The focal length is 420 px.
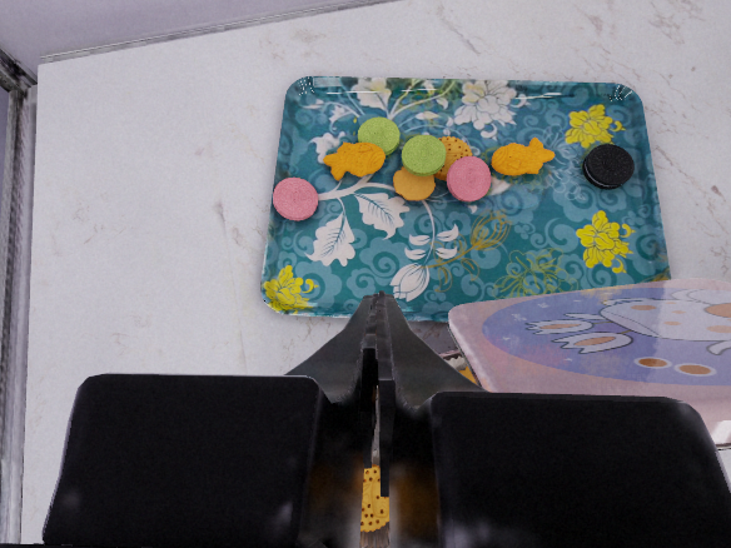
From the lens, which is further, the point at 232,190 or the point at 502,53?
the point at 502,53

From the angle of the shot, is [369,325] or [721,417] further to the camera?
[721,417]

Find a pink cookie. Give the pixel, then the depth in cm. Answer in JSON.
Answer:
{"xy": [475, 173], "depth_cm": 42.2}

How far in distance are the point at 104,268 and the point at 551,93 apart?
50.3 cm

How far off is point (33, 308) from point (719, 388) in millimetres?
521

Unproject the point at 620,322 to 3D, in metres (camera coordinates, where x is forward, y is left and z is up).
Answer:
(0.221, -0.133, -0.025)

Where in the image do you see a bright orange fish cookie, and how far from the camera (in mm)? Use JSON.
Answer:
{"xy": [371, 157], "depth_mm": 429}

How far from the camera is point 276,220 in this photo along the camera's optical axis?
421 millimetres

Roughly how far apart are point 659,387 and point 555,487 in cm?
15.0

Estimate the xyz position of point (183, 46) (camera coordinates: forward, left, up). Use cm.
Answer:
(50.5, 21.7, 27.0)

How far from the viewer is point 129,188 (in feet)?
1.479

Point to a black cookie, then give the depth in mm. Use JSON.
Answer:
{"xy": [603, 162], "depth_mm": 427}

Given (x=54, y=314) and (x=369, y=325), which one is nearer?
(x=369, y=325)

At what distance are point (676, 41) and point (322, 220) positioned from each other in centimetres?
45.9

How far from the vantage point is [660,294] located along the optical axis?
0.864 feet

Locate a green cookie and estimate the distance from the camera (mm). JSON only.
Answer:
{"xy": [382, 126], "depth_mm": 450}

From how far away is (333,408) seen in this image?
0.045 metres

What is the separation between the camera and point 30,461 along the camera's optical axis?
1.223 ft

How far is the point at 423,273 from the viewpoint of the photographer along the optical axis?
41.0 centimetres

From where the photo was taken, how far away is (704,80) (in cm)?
47.3

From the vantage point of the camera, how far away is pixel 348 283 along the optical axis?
40.9 centimetres
